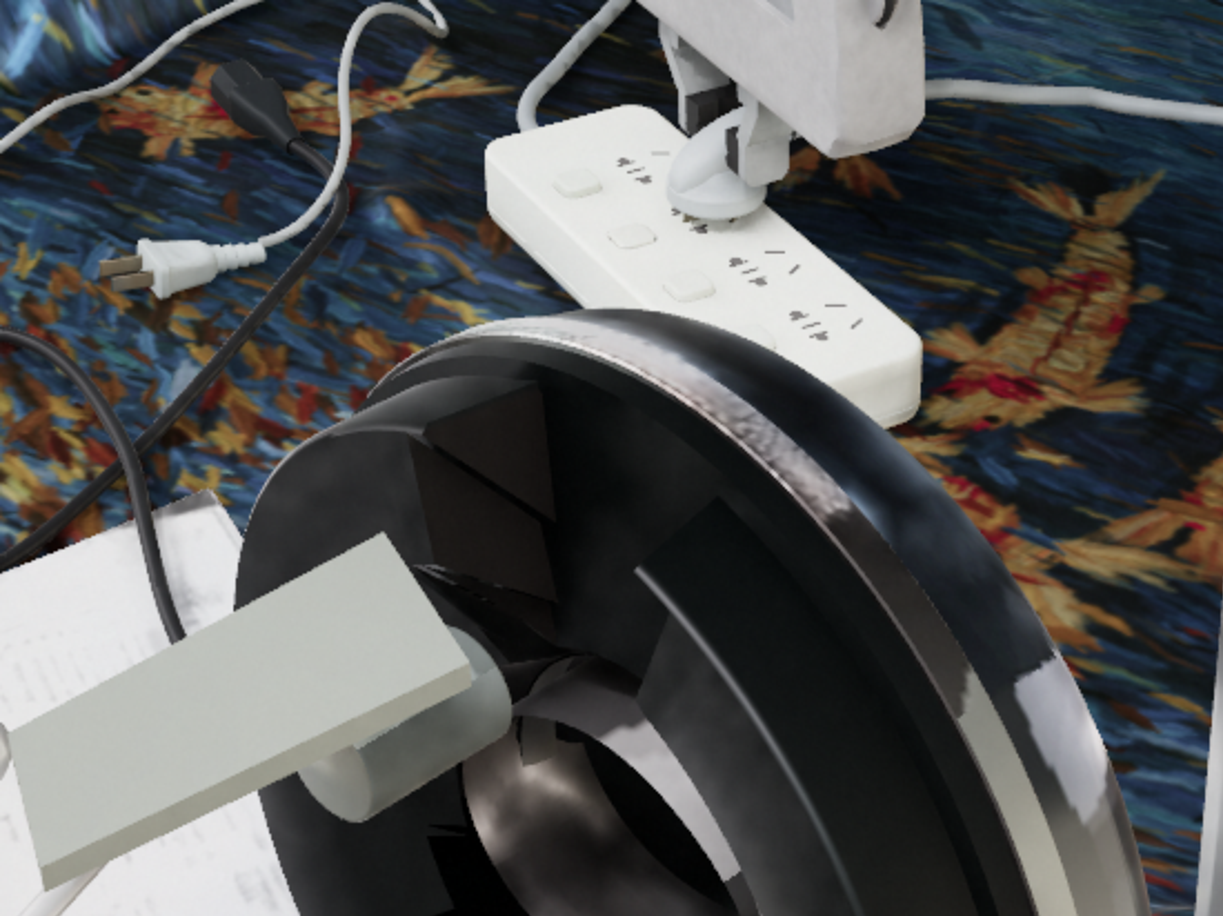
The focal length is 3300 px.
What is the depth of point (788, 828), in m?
0.633
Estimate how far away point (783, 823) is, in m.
0.634
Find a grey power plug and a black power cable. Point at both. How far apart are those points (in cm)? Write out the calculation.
Grey power plug: pixel (721, 187), depth ~ 117.7 cm
Black power cable: pixel (132, 452), depth ~ 109.1 cm
Difference in the image plane ~ 21.4 cm
Depth difference = 117.7 - 109.1 = 8.6 cm
Straight-line distance = sqrt(difference in the image plane**2 + depth difference**2) = sqrt(21.4**2 + 8.6**2) = 23.1 cm
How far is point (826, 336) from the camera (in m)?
1.130
